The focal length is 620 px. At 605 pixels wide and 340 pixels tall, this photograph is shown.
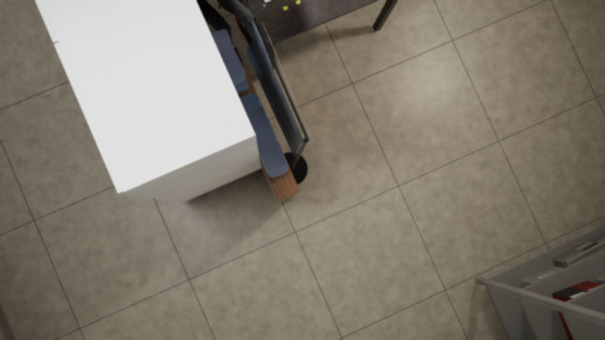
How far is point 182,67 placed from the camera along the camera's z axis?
189.5 cm

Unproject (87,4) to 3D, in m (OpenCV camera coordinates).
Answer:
(-0.655, -0.504, 1.893)

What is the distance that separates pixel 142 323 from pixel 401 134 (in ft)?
5.47

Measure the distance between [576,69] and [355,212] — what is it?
4.750 ft

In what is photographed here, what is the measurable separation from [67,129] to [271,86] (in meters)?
1.46

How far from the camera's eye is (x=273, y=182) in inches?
107.07

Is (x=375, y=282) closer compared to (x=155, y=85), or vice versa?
(x=155, y=85)

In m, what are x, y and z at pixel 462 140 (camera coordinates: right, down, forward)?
(0.861, -0.159, 3.345)

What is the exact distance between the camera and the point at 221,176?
275.1 cm

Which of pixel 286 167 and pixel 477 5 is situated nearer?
pixel 286 167

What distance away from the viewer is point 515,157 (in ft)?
11.00

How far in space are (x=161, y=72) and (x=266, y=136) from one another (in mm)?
812

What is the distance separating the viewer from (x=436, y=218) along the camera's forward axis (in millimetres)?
3307

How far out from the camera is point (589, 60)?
3414mm

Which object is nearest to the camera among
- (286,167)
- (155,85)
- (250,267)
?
(155,85)

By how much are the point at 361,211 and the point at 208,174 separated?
1.13 meters

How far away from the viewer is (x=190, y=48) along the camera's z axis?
6.234 ft

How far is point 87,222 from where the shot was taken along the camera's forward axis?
3209mm

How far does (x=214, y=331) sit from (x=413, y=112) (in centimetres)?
155.2

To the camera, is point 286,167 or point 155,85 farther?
point 286,167

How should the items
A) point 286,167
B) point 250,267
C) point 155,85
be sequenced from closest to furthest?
point 155,85
point 286,167
point 250,267

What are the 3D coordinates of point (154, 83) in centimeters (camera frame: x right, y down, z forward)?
(-45.0, -26.1, 188.7)

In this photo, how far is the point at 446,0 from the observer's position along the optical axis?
3.40 m
